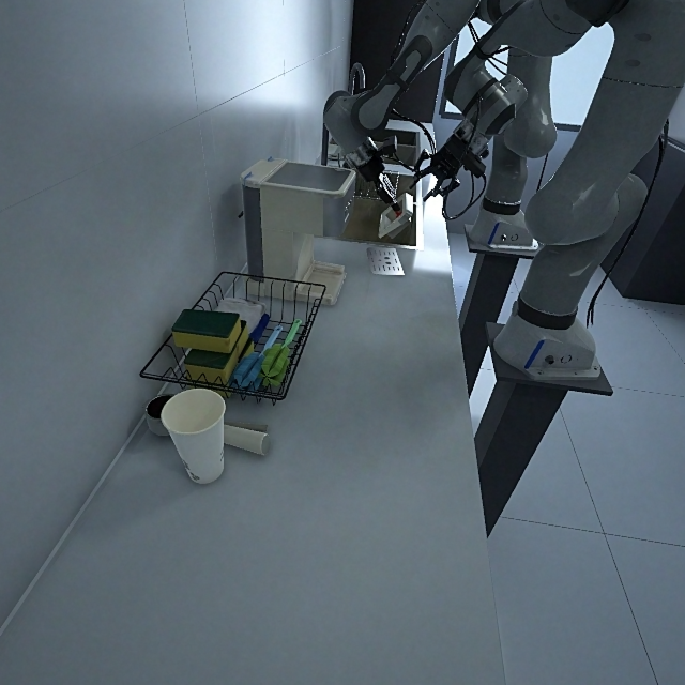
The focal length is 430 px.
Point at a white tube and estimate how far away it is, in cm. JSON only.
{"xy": [252, 440], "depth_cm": 69.1}
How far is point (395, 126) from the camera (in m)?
2.706
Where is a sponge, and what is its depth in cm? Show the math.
Location: (224, 338)
Endpoints: (171, 328), (239, 333)
Apparent size = sqrt((239 - 171)^2 + (333 - 328)^2) = 68 px
Actual size: about 11.6 cm
Distance from the camera = focal length * actual size / apparent size = 430 * 11.6 / 68 = 73.4 cm
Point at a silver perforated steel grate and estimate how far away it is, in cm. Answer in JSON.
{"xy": [394, 264], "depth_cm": 125.4}
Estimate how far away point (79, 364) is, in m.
0.568
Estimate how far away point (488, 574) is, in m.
0.582
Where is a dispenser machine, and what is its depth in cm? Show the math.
Location: (248, 179)
Endpoints: (246, 255), (265, 159)
Apparent size = sqrt((265 - 246)^2 + (255 - 159)^2) = 98 px
Actual size: about 23.0 cm
Distance from the camera = focal length * actual size / apparent size = 430 * 23.0 / 98 = 100.9 cm
